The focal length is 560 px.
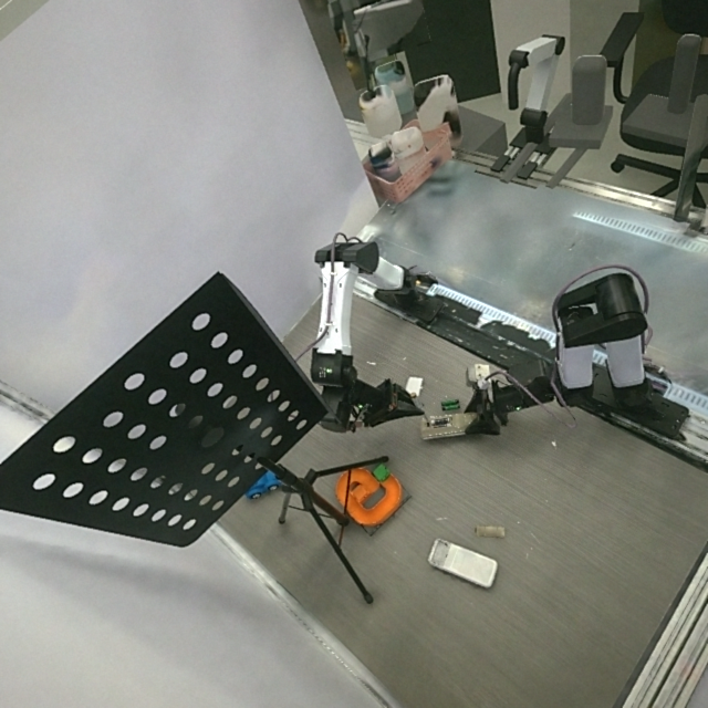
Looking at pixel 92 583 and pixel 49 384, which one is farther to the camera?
pixel 49 384

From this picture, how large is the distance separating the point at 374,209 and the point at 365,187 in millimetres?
94

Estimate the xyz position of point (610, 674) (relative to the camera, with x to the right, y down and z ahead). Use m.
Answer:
(0.448, 0.560, 0.976)

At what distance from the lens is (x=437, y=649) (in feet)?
3.546

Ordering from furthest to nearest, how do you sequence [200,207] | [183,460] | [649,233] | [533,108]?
[533,108], [649,233], [200,207], [183,460]

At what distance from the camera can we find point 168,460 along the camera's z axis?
746mm

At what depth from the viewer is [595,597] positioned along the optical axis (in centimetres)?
104.1

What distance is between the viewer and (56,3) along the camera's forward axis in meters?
0.917

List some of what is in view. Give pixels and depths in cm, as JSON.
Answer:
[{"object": "beige remote", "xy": [459, 427], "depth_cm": 125.1}, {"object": "black stand", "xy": [193, 444], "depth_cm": 76.2}, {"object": "white remote control", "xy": [462, 560], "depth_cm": 113.2}]

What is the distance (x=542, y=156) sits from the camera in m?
1.643

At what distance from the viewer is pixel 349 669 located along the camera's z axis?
3.737 feet

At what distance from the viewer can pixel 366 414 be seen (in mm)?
1215

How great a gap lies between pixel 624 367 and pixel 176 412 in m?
0.782

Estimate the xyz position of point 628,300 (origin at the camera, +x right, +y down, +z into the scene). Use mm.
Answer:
(428, -83, 869)

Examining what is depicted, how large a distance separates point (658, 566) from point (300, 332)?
102.2cm

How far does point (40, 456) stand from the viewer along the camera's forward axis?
0.576m

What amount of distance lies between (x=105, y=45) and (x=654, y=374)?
126.9cm
